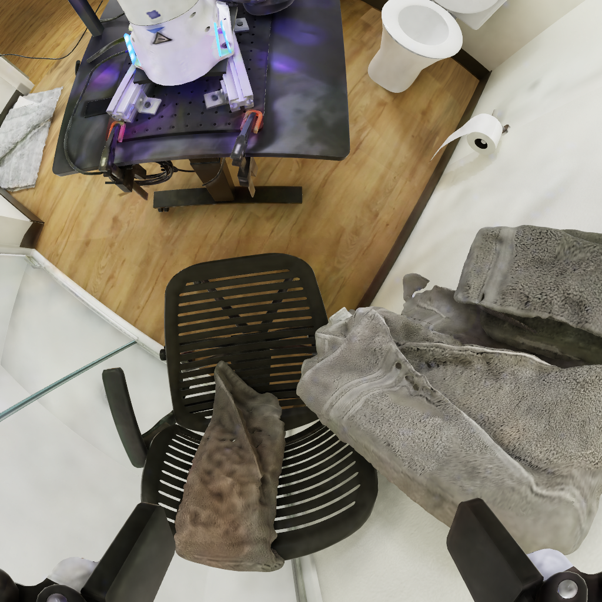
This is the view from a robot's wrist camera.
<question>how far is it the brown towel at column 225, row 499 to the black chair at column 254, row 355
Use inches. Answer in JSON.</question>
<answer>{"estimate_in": 15.9}</answer>
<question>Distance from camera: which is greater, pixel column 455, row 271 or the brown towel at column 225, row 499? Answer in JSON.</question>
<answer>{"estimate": "pixel column 455, row 271"}</answer>
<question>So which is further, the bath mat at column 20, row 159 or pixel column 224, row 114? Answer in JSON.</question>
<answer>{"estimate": "bath mat at column 20, row 159"}</answer>
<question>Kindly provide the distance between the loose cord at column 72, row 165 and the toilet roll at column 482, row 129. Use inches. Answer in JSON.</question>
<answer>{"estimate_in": 43.2}</answer>
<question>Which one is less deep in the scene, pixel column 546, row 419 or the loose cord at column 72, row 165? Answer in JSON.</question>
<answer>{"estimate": "pixel column 546, row 419"}</answer>
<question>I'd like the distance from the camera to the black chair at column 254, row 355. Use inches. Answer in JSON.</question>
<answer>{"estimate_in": 31.3}</answer>
